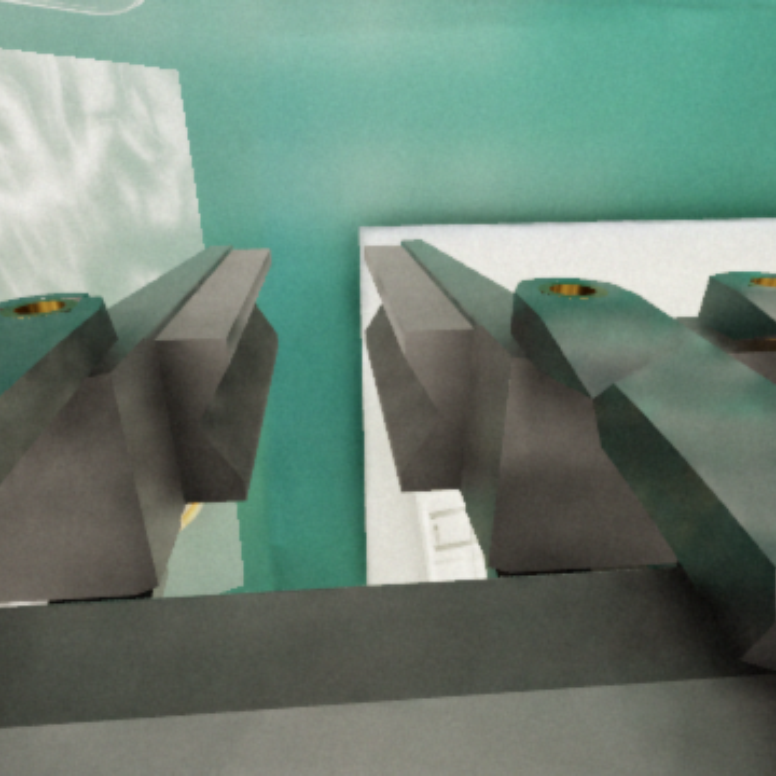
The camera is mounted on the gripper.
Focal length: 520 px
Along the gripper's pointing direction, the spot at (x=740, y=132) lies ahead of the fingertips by 3 inches.
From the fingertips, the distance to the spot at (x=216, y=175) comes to 3 inches.
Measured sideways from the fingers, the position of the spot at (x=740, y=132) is 6 inches to the right.
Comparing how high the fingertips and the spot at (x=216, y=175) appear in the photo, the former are lower.
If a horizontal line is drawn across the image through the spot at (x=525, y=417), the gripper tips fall above it.
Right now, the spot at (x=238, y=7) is 4 inches from the gripper tips.
